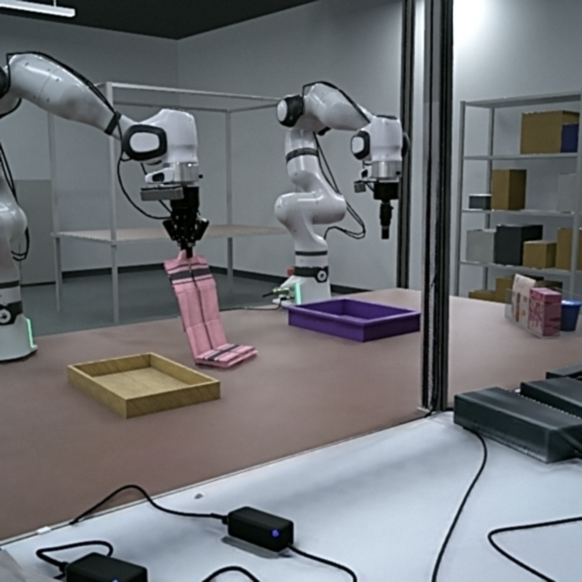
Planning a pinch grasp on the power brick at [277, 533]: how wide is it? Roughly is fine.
4 cm.
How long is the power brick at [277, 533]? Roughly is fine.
9 cm.
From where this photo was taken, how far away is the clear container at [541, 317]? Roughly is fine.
207 cm.
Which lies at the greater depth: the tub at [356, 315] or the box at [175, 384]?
The tub.
